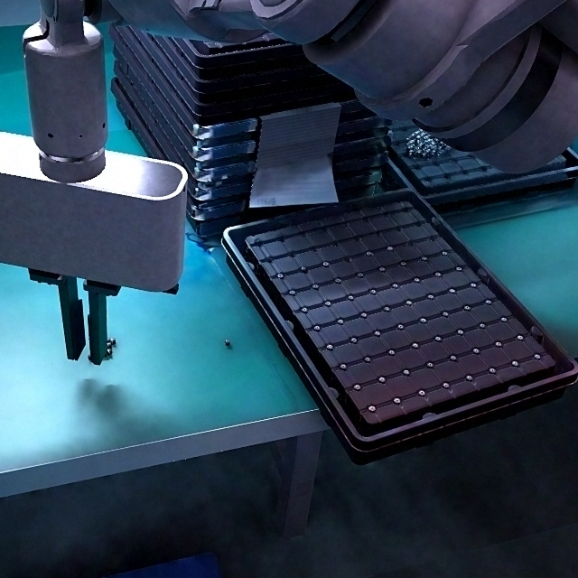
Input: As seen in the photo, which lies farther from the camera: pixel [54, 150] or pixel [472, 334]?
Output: That's pixel [472, 334].
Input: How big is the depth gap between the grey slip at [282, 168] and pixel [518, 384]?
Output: By about 5 inches.
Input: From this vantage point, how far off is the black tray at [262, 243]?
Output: Roughly 35 inches.
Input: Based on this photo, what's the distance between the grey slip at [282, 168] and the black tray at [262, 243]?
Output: Roughly 3 inches.
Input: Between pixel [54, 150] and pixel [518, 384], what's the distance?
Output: That's roughly 17 inches.
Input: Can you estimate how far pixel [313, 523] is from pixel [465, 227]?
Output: The distance is about 28 inches.
